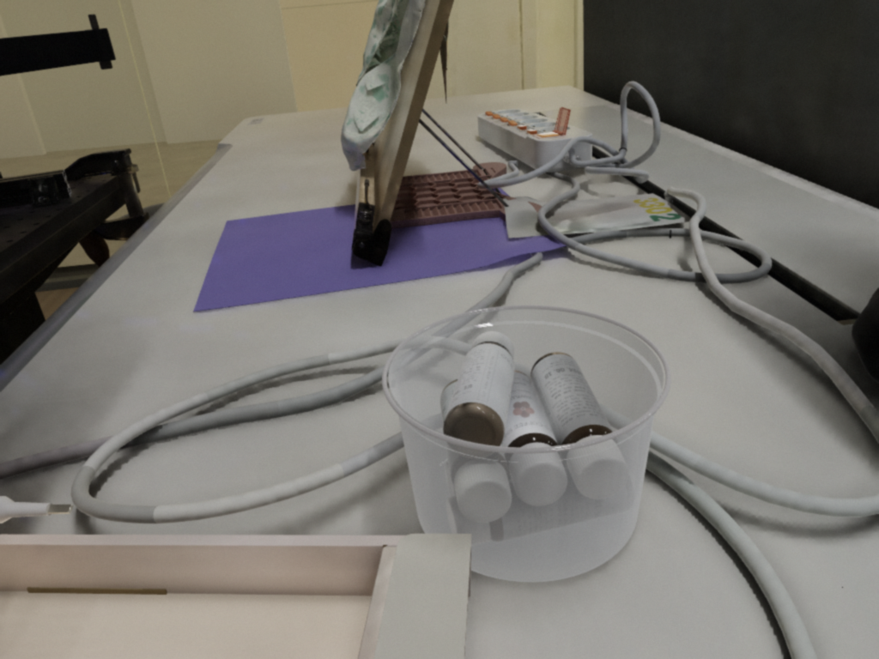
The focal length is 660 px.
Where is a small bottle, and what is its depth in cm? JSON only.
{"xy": [483, 407], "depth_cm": 25.1}
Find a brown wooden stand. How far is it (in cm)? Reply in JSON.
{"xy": [439, 201], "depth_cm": 73.8}
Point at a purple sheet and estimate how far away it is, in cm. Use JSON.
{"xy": [251, 267], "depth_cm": 61.9}
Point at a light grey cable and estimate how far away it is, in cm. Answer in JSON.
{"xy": [204, 424], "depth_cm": 37.9}
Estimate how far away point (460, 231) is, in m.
0.664
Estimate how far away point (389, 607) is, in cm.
22.4
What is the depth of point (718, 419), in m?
0.352
